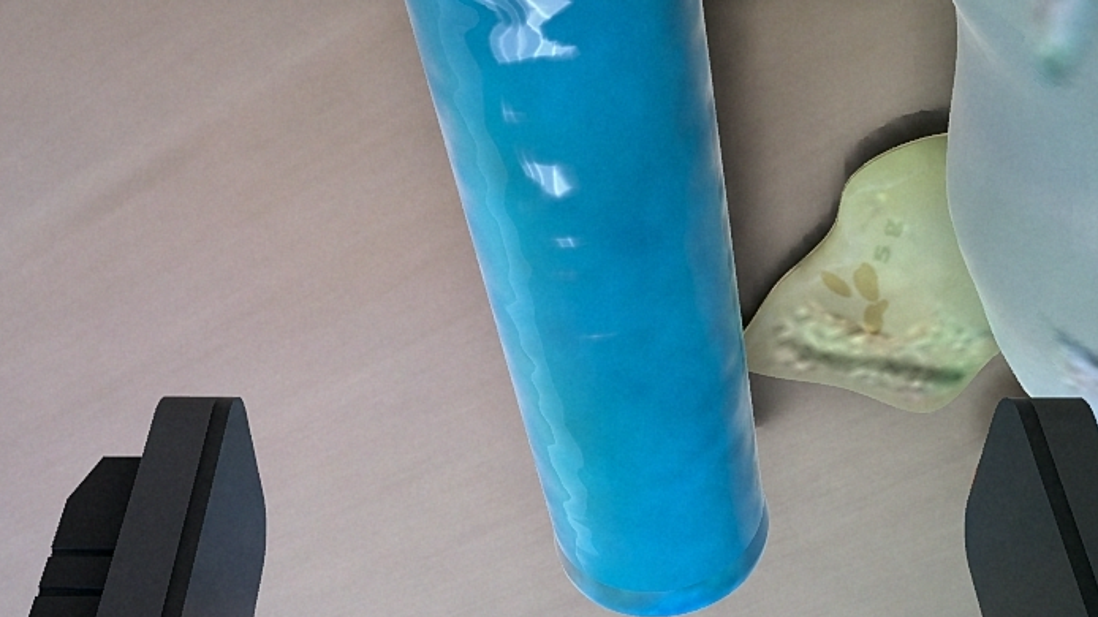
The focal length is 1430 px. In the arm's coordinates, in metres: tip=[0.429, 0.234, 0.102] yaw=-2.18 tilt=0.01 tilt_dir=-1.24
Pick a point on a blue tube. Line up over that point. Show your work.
Blue tube: at (620, 356)
Where the gripper would land: (593, 4)
Gap right in the image ≈ 0.006 m
Gap up in the image ≈ -0.066 m
Image right, in the arm's axes = (cos(yaw), sin(yaw)) = (cos(-2.18), sin(-2.18)) = (-0.572, -0.820)
Image up, in the arm's axes = (-sin(yaw), cos(yaw)) = (0.820, -0.572)
Move = gap right * image right + gap up * image up = 0.006 * (-0.572, -0.820) + (-0.066) * (0.820, -0.572) = (-0.058, 0.033) m
Goal = tip + move = (0.429, 0.234) + (-0.058, 0.033) = (0.371, 0.267) m
Length of the move = sqrt((-0.058)^2 + 0.033^2) = 0.067 m
Lined up already (within 0.02 m)? 0.067 >= 0.02, so no
